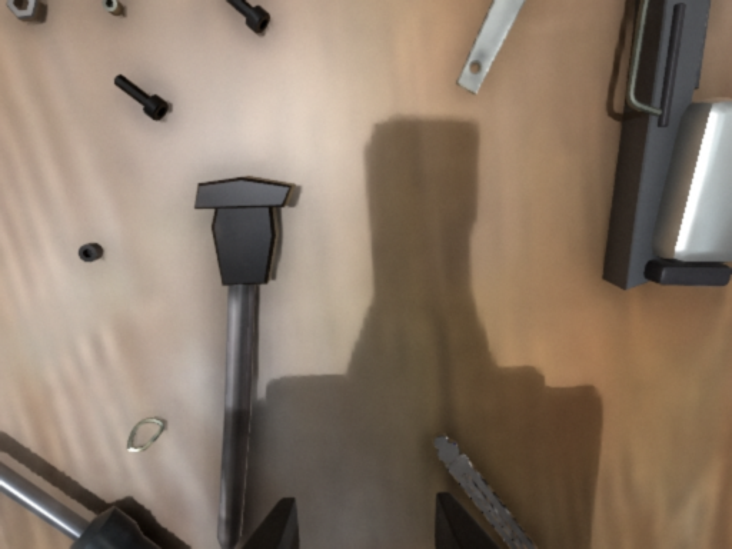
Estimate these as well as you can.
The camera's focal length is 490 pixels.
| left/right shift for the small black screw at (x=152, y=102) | 49 millimeters left |
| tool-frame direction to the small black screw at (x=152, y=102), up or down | up |
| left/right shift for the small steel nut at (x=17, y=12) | 78 millimeters left |
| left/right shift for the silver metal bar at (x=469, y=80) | 26 millimeters right |
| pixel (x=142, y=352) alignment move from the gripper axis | 60 millimeters left, then 20 millimeters up |
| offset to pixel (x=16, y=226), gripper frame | 88 millimeters left, then 54 millimeters up, then 40 millimeters forward |
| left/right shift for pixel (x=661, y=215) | 70 millimeters right |
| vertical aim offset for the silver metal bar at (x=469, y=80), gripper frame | 89 millimeters up |
